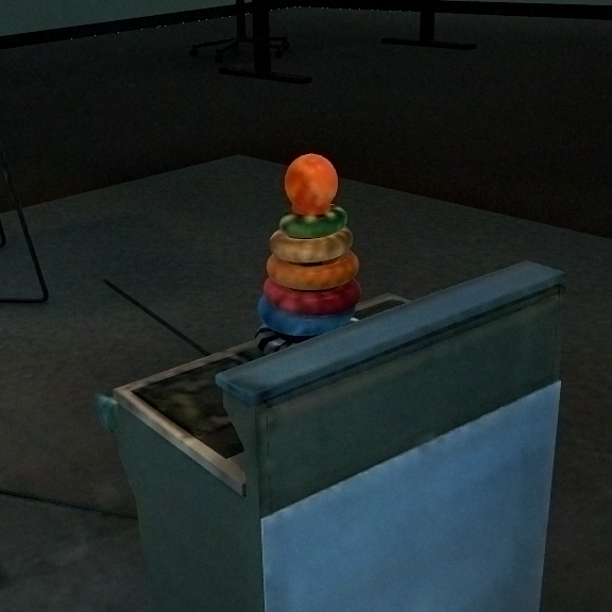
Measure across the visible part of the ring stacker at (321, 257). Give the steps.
True size ≈ 8.1 cm
Endpoints: (272, 252), (357, 261)
Size in the image = √((357 - 272)² + (261 - 252)²) = 85 px
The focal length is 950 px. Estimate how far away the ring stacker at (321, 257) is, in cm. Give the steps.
Distance from the camera = focal length · true size / size in the image = 950 · 8.1 / 85 = 90.5 cm
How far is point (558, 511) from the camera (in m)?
1.316
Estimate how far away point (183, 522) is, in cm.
85.0
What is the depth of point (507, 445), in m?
0.888
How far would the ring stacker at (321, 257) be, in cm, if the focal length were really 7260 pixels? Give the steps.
Distance from the camera = focal length · true size / size in the image = 7260 · 8.1 / 85 = 691.8 cm
